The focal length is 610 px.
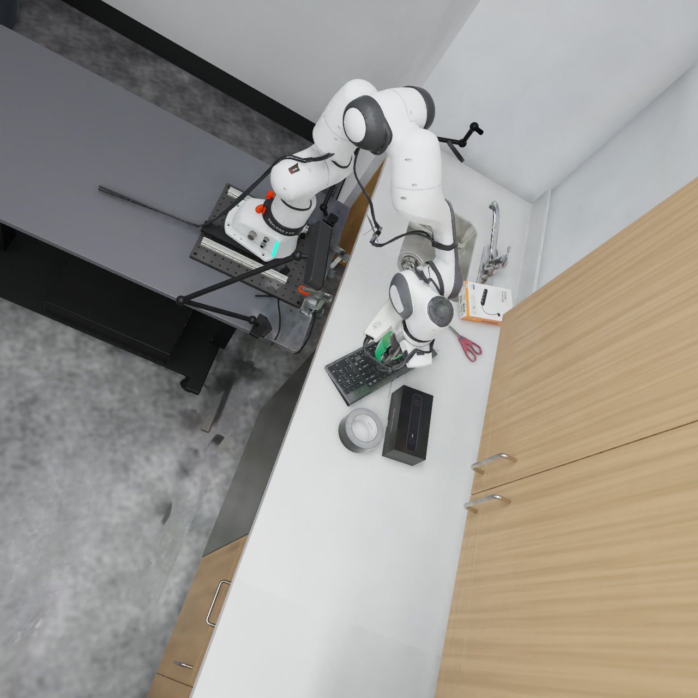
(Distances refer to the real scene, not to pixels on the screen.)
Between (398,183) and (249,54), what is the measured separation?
206.1 centimetres

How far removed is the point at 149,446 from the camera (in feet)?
7.638

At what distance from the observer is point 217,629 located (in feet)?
4.541

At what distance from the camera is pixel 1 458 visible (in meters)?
2.113

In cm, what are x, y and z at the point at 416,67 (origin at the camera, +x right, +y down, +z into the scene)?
(28.0, -116.3, 252.0)

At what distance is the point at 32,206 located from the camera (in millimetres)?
1639

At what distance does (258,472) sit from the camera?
74.53 inches

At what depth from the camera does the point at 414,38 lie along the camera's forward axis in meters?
2.659

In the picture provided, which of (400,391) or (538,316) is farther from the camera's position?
(400,391)

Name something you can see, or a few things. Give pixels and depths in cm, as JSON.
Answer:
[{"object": "tape roll", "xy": [347, 435], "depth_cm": 165.5}, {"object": "faucet", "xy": [494, 229], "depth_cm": 212.5}]

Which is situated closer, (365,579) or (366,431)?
(365,579)

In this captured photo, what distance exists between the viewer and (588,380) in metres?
1.026

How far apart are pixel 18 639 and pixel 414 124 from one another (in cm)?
194.1

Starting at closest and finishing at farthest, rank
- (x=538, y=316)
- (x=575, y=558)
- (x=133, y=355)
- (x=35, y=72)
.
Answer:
(x=575, y=558) < (x=538, y=316) < (x=35, y=72) < (x=133, y=355)

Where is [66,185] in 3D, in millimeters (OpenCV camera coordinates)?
(-788, -455, 1702)

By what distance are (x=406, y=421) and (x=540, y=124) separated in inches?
47.03

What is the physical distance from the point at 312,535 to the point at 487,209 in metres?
1.411

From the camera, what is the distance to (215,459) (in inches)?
94.88
